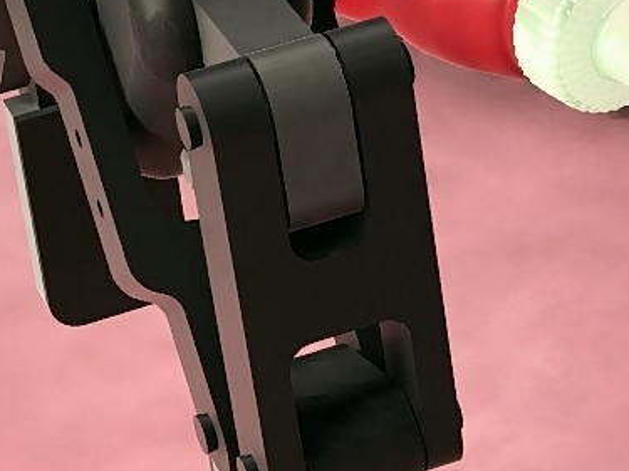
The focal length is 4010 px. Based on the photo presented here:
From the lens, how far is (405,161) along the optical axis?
0.453 m

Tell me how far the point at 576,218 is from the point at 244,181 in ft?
1.243

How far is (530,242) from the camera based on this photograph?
815 millimetres

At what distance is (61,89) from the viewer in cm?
49.0

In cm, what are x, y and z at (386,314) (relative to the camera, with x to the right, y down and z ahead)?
(0.8, 0.9, 46.1)

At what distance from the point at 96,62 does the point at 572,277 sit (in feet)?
1.081

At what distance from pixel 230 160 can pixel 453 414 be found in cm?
4.7

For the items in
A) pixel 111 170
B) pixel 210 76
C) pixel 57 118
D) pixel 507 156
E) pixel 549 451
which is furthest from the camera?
pixel 507 156

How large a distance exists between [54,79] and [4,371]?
314mm

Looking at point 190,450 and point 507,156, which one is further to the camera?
point 507,156

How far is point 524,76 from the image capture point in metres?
0.852

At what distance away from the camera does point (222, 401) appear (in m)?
0.485

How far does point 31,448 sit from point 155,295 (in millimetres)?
292

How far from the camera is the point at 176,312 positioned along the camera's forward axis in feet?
1.605

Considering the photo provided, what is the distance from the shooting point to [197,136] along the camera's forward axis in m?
0.446

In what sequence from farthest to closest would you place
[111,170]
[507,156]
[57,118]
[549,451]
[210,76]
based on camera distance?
[507,156], [549,451], [57,118], [111,170], [210,76]

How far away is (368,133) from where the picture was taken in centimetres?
44.9

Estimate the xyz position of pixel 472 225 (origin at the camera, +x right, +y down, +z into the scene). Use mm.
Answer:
(32, -2, 822)

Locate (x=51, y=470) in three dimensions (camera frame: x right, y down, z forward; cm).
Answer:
(-5.0, 4.5, 77.0)

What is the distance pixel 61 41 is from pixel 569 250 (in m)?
0.338

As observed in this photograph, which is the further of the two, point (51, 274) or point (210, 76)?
point (51, 274)

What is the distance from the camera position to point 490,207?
0.827 meters

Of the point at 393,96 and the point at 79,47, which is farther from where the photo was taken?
the point at 79,47
